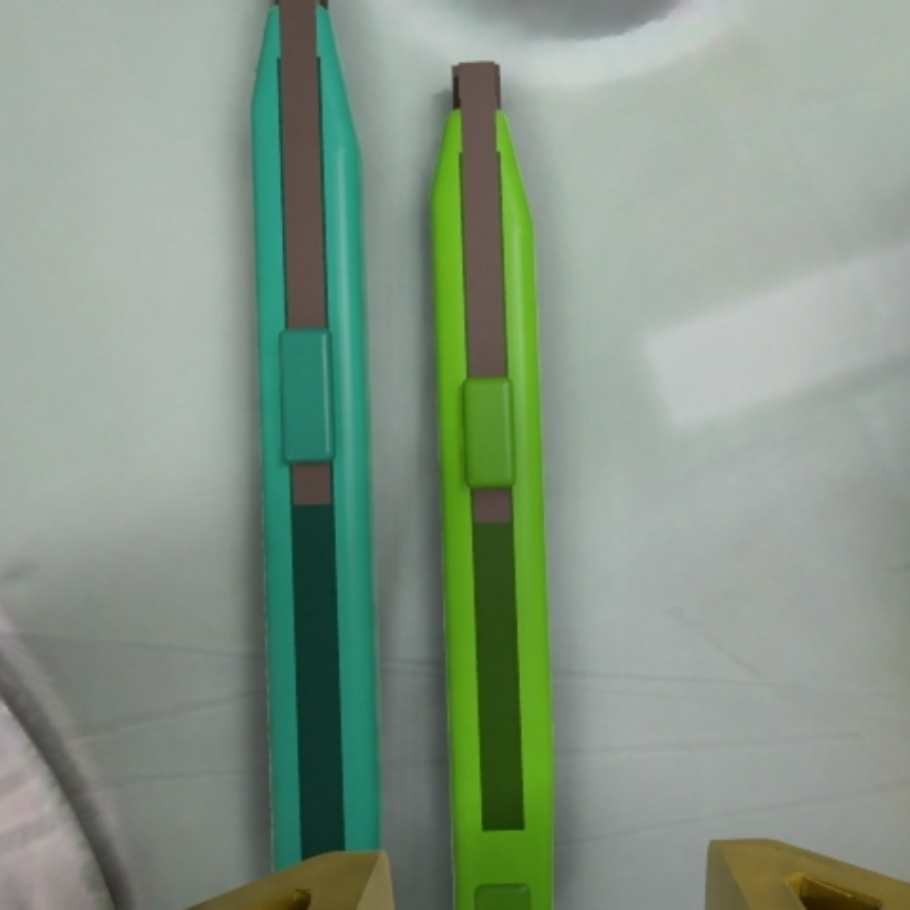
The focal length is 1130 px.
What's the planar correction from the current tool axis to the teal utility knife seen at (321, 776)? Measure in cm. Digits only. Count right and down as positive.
[-2.6, 2.2]
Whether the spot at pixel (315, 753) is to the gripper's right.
no
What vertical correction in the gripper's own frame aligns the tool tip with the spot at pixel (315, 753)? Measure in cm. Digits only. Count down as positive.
1.9
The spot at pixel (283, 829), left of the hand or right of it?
left
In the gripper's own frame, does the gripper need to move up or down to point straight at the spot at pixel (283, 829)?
down
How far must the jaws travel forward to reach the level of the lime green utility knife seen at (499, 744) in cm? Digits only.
4.1
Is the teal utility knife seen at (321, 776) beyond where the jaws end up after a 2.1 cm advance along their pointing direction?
yes
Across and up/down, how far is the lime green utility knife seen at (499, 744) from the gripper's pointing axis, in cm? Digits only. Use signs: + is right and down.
[-0.5, 1.8]
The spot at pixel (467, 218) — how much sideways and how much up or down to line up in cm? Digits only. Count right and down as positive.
[-0.8, -3.9]
